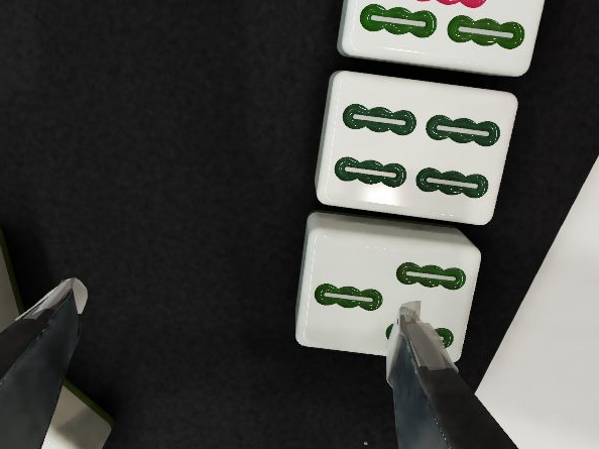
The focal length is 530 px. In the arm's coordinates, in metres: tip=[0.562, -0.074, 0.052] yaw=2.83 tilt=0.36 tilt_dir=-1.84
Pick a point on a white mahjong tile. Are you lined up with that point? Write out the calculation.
White mahjong tile: at (389, 128)
Spot straight below the gripper: (254, 245)
Error right in the picture ≈ 0.031 m
Error up in the picture ≈ 0.040 m
Picture right, in the arm's axes = (cos(yaw), sin(yaw)) = (cos(2.83), sin(2.83)) = (-0.952, 0.307)
Picture up, in the arm's axes = (-sin(yaw), cos(yaw)) = (-0.307, -0.952)
Move = error right · picture right + error up · picture up = 0.031 · (-0.952, 0.307) + 0.040 · (-0.307, -0.952) = (-0.042, -0.029) m
Target = tip + move = (0.562, -0.074) + (-0.042, -0.029) = (0.520, -0.103) m
Length of the move = √((-0.042)² + (-0.029)²) = 0.051 m
Lined up (within 0.02 m)? 0.051 ≥ 0.02, so no
